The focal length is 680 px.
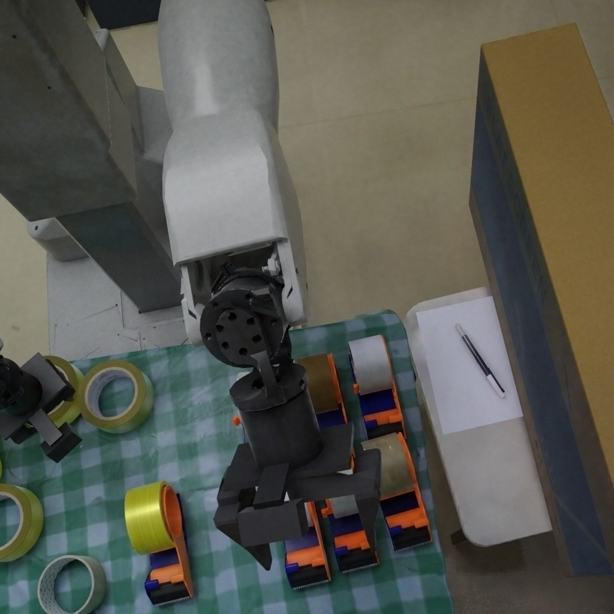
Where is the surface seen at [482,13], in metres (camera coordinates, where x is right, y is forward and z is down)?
(0.483, 1.855, -0.805)

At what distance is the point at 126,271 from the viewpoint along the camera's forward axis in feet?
3.921

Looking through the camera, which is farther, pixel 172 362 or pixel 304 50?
pixel 304 50

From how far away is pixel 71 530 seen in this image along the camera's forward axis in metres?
1.026

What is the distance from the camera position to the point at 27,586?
3.289ft

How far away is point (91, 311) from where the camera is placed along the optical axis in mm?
1382

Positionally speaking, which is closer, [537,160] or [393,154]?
[537,160]

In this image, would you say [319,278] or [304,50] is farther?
[304,50]

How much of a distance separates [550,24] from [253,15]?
1.511 meters

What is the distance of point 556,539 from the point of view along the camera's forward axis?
0.954 metres

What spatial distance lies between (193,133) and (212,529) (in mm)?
665

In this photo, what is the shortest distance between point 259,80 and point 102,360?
69.5cm

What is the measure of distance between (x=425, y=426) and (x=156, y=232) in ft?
2.349

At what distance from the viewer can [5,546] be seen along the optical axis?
987 millimetres

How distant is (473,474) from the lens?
1.018m

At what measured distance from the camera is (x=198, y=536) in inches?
39.50

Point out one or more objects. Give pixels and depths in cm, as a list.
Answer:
- tape dispenser [411,511]: 97.2 cm
- yellow tape roll [145,507]: 93.1 cm
- white empty core [48,599]: 96.8 cm
- white slab [499,458]: 102.3 cm

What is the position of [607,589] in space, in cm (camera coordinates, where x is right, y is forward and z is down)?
(58.3, 131.3, 54.8)
